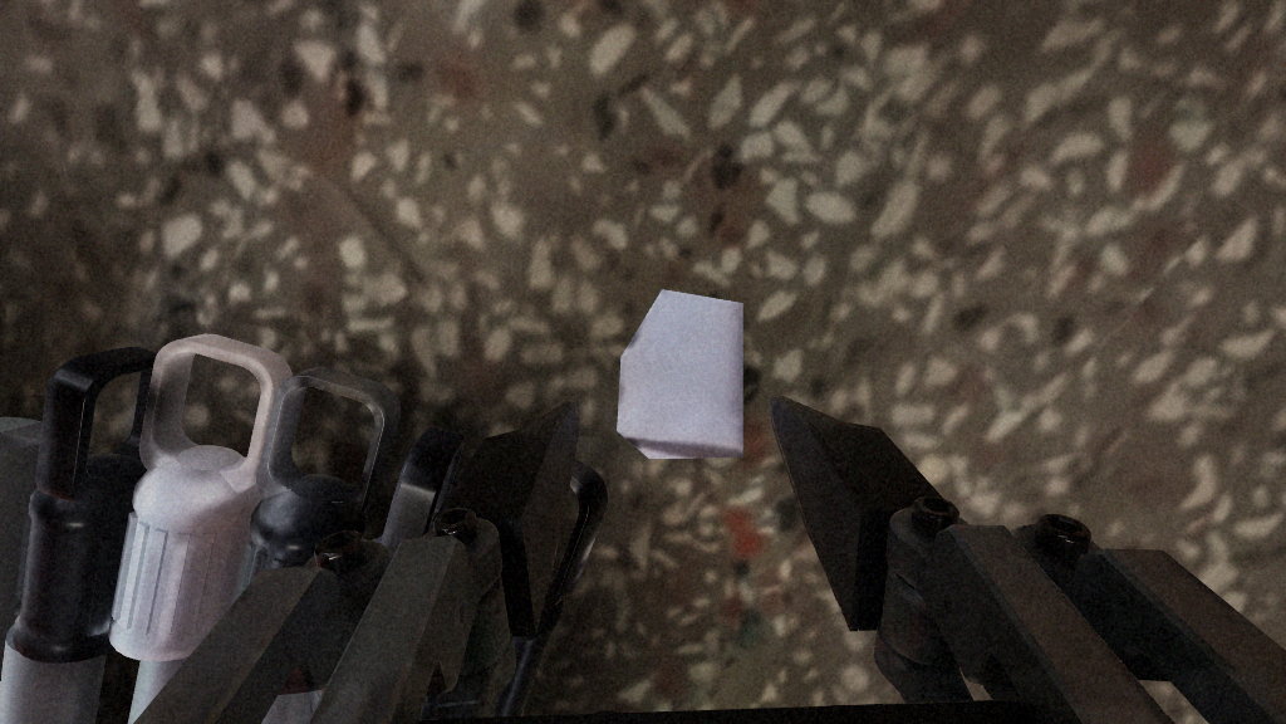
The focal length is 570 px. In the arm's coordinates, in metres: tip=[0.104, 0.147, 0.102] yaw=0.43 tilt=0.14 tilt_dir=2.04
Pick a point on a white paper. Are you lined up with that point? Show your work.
White paper: at (705, 411)
Where the gripper would land: (672, 394)
Gap right in the picture: about 0.009 m
Gap up in the picture: about -0.005 m
Picture right, in the arm's axes = (cos(yaw), sin(yaw)) = (cos(0.43), sin(0.43)) = (0.909, 0.417)
Picture up, in the arm's axes = (-sin(yaw), cos(yaw)) = (-0.417, 0.909)
Move = gap right * picture right + gap up * picture up = 0.009 * (0.909, 0.417) + (-0.005) * (-0.417, 0.909) = (0.010, -0.001) m
New position = tip + move = (0.104, 0.147) + (0.010, -0.001) = (0.114, 0.146) m
Length of the move = sqrt(0.010^2 + (-0.001)^2) = 0.010 m
Lined up (within 0.02 m)? 0.010 < 0.02, so yes
